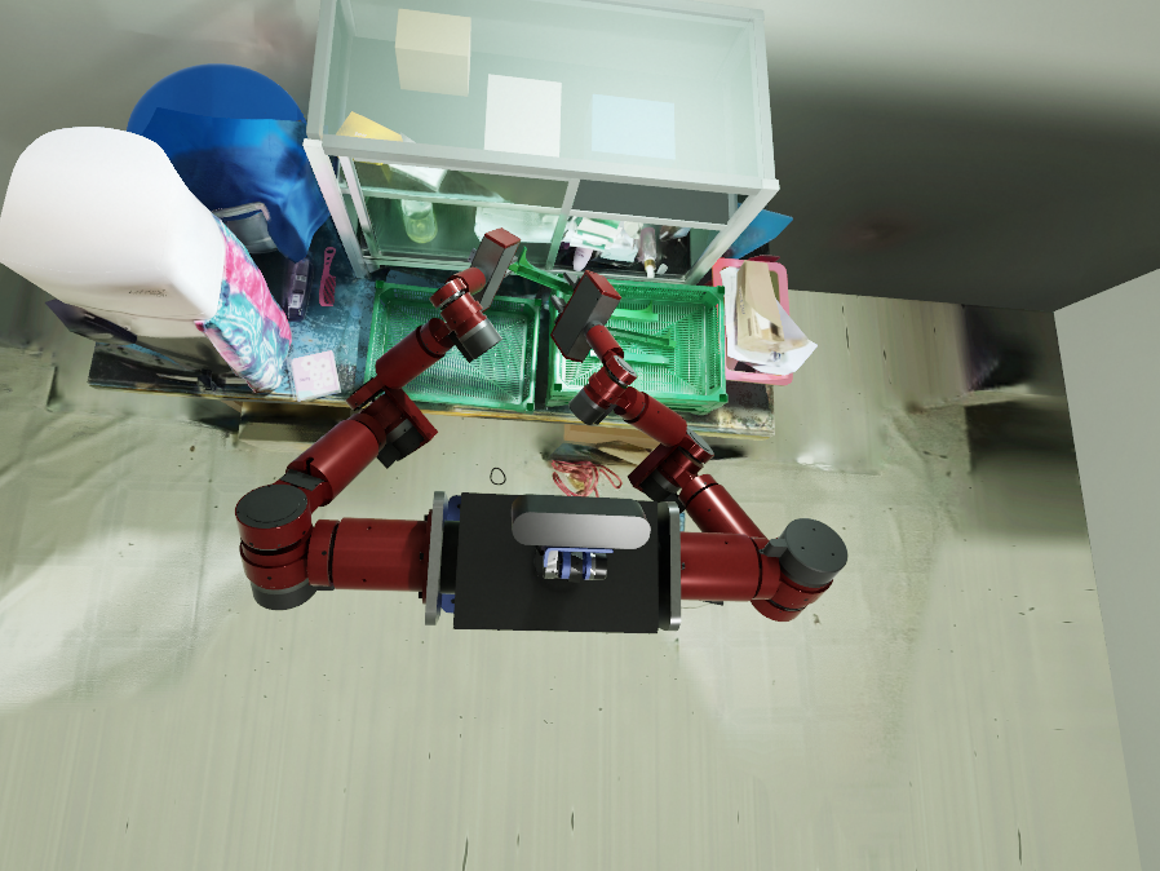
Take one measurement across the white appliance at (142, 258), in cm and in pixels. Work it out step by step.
True size ~ 26.5 cm
Edge pixels: (101, 316), (191, 192)
Apparent size = sqrt((191 - 101)**2 + (316 - 192)**2) = 153 px
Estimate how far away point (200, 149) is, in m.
1.193
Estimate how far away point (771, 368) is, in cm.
150.2
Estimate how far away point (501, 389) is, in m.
1.549
